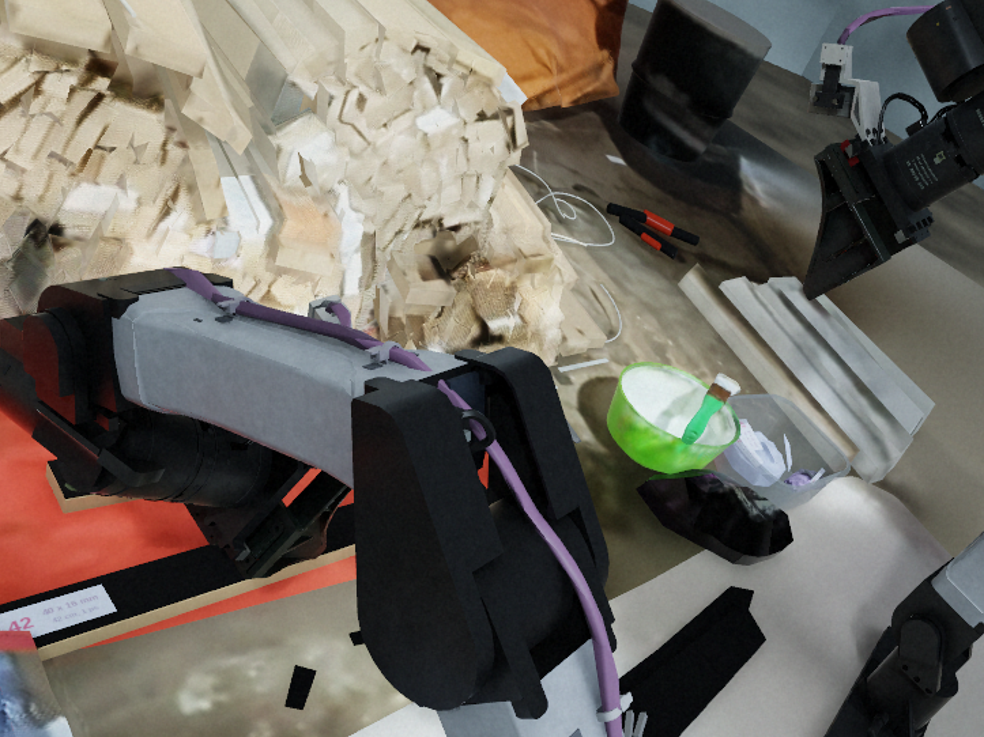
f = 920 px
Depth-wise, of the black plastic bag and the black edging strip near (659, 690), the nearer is the black edging strip.
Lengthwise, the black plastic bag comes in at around 6.2 inches.
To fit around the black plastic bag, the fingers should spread 3.1 inches.
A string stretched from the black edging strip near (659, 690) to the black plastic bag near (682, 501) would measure 8.4 inches.
